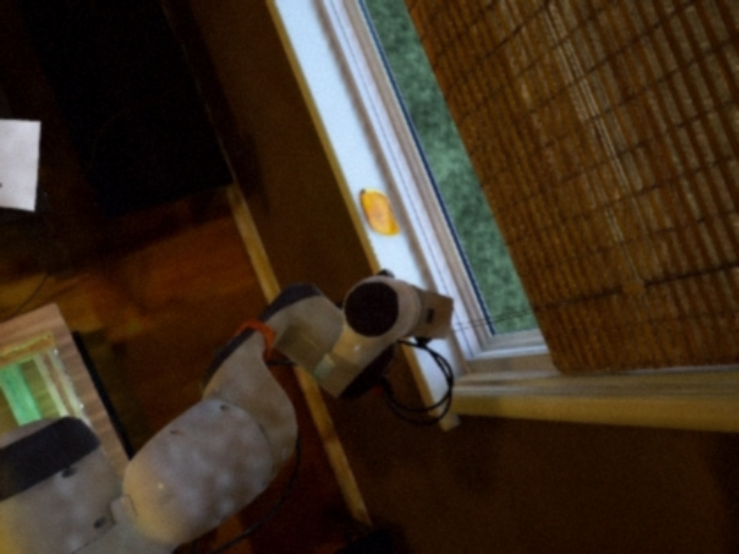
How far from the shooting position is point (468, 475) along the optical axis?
128.2 cm

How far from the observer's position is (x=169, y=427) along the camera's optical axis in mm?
566

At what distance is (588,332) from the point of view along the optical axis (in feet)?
2.778

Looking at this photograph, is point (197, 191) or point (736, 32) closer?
point (736, 32)

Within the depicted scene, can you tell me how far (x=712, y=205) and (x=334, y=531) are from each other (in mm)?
1790

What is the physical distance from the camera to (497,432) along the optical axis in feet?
3.667

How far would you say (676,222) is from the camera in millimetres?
676

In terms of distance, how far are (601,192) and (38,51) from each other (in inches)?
58.04

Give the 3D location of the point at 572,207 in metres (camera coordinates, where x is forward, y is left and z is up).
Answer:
(0.804, -0.264, 0.091)

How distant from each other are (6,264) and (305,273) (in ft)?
3.016

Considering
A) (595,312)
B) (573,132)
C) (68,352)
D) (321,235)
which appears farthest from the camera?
(321,235)

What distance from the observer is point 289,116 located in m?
1.484

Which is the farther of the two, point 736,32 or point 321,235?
point 321,235

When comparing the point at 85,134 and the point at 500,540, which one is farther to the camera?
the point at 85,134

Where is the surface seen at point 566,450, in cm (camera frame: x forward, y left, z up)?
(95.1, -30.4, -26.8)

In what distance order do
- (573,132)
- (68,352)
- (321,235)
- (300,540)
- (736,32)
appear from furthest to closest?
(300,540) > (321,235) > (68,352) > (573,132) > (736,32)

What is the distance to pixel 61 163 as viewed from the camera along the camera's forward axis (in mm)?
1973

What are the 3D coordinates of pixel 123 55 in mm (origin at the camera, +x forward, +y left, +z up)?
(1652, 659, 593)

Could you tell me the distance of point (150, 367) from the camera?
196.5 centimetres

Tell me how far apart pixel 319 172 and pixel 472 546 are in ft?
3.010

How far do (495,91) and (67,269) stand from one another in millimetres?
1541

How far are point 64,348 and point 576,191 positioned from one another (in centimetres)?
97.6

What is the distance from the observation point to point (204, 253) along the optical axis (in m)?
2.088
